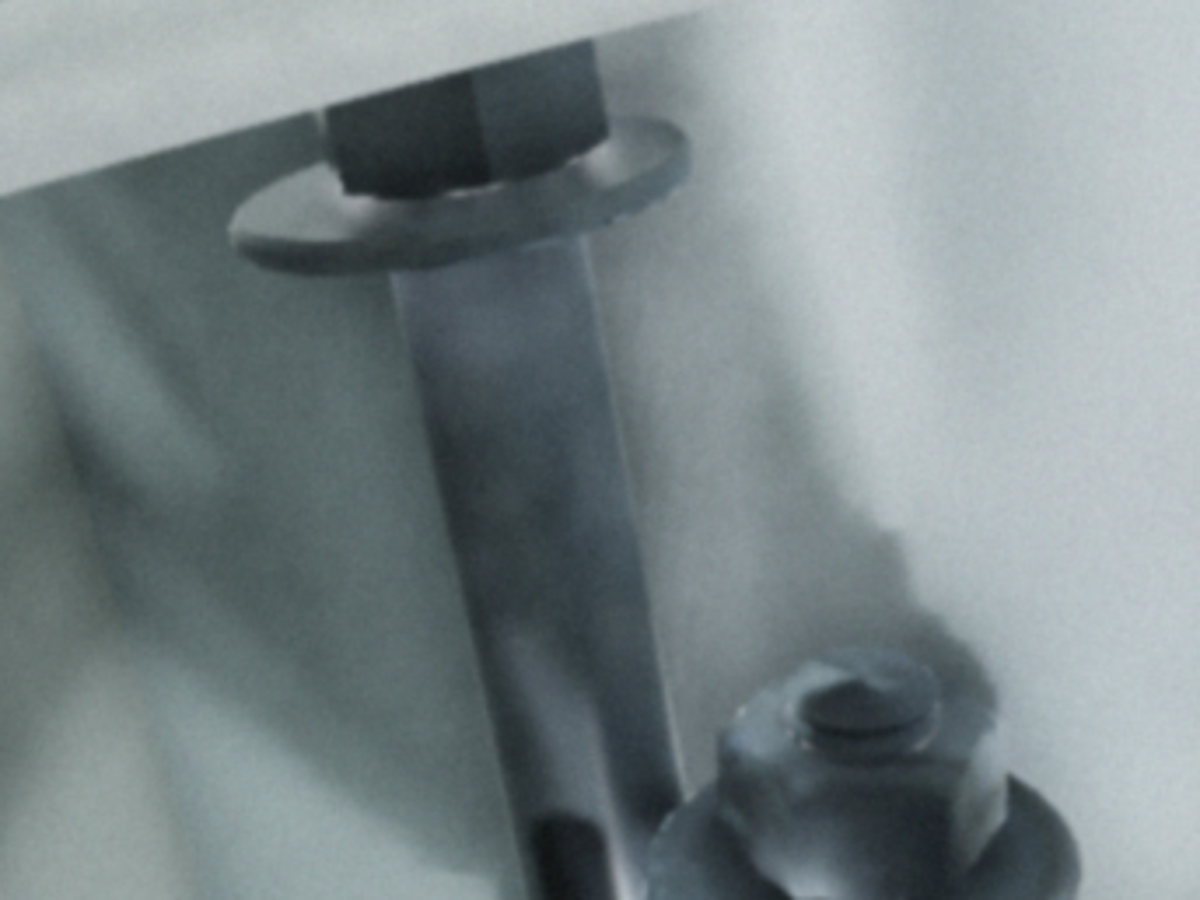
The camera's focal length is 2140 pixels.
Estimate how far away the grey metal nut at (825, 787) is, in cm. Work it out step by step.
Actual size: about 1.5 cm
Edge pixels: (717, 785), (1007, 792)
Apparent size = sqrt((1007 - 717)^2 + (792 - 785)^2) = 290 px
Distance = focal length * actual size / apparent size = 2140 * 1.5 / 290 = 11.1 cm
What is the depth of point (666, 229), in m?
0.11
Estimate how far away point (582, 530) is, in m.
0.11
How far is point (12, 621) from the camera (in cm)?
11.7
